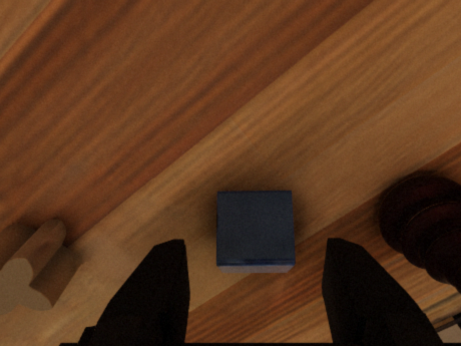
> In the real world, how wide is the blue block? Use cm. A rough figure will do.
3cm
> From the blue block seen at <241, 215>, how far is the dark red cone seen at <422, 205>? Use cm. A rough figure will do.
6cm
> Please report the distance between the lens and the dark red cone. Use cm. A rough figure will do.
12cm
